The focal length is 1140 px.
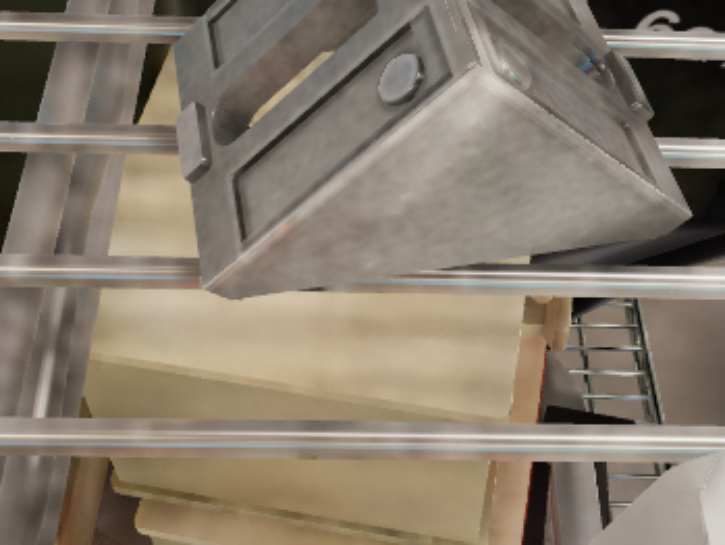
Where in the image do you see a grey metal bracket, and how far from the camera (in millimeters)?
(512, 157), 112 millimeters

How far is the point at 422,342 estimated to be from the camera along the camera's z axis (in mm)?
364

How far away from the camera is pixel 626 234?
12.6cm

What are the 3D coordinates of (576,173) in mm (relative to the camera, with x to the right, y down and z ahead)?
(22, -10, 116)

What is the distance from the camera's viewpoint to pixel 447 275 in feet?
0.41

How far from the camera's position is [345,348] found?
36.3 cm

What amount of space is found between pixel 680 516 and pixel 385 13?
0.06 metres

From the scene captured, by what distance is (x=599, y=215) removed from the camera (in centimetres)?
12.2

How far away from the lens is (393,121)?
0.11 m

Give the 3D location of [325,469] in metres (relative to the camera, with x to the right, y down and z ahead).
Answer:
(-0.013, 0.069, 0.409)

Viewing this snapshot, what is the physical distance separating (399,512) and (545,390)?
179 millimetres

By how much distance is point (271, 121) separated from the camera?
0.12m

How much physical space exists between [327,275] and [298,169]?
0.041 feet

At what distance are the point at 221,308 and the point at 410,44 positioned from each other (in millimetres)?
269

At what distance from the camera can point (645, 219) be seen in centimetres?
12.5
